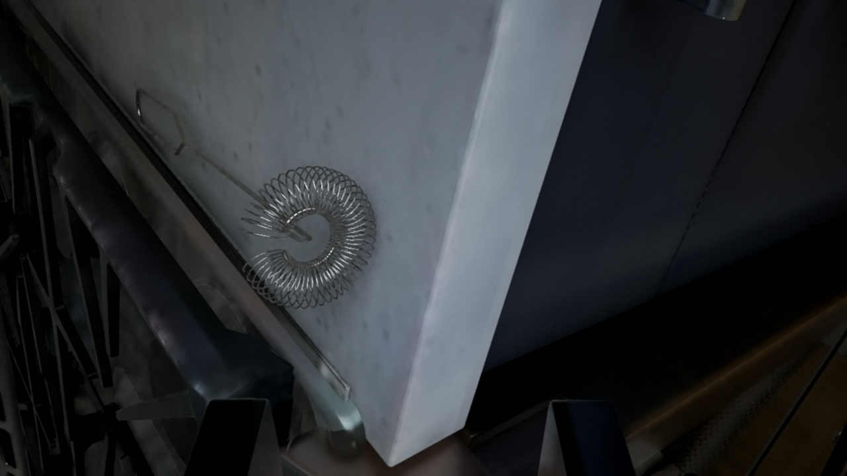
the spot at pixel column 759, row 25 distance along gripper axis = 9.3 in
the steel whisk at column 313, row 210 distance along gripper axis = 4.9 in
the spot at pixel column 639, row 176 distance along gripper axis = 8.2 in
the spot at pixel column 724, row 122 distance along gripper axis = 9.5 in
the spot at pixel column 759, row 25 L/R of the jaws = Right
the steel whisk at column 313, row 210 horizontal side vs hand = Left
